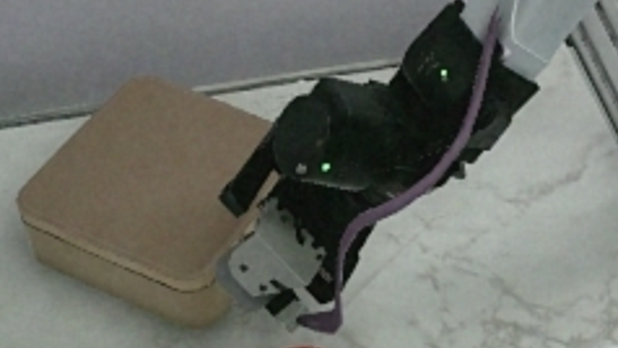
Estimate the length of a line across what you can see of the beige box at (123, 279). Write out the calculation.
True size ~ 17.7 cm
Edge pixels: (31, 251), (225, 311)
Size in pixels = sqrt((225 - 31)**2 + (311 - 251)**2) = 203 px
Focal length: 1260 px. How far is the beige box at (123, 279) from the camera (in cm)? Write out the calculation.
Distance from the camera = focal length * true size / size in pixels = 1260 * 17.7 / 203 = 109.9 cm
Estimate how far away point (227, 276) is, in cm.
87.2
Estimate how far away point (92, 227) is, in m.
1.017
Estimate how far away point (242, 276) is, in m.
0.871
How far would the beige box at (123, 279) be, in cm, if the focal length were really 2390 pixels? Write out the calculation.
Distance from the camera = focal length * true size / size in pixels = 2390 * 17.7 / 203 = 208.4 cm
